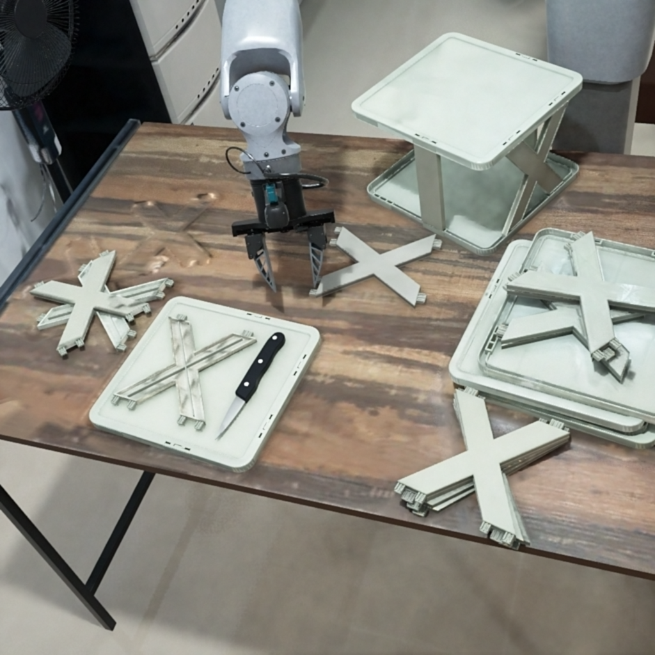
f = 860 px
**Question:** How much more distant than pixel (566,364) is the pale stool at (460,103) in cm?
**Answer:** 17.7 centimeters

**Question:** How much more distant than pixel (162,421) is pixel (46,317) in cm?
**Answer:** 17.5 centimeters

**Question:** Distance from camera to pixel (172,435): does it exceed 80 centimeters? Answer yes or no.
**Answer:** yes

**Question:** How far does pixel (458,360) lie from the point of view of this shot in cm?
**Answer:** 110.5 centimeters

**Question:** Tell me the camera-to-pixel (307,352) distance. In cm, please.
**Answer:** 118.8 centimeters

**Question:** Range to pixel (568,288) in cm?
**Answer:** 109.3 centimeters

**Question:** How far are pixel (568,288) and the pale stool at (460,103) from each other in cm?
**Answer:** 33.4 centimeters

